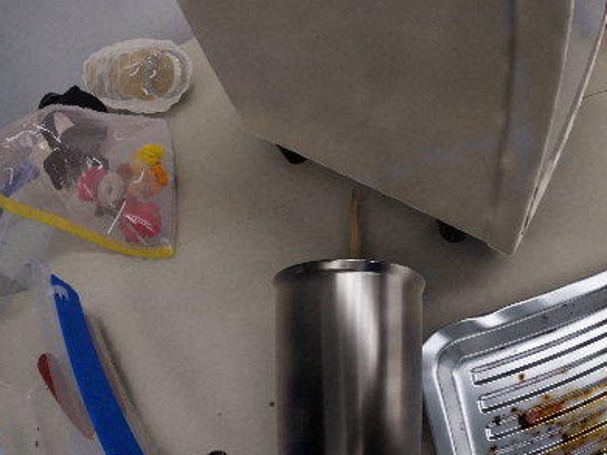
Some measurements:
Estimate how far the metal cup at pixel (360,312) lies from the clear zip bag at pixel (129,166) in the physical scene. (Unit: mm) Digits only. 204
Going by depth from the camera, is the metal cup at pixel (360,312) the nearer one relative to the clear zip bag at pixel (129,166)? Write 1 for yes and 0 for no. 1
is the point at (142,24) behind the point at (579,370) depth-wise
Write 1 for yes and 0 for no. 1
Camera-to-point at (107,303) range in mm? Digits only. 222
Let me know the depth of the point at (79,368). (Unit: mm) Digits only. 131
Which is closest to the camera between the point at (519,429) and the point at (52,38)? point at (519,429)
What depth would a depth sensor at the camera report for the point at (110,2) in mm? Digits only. 400
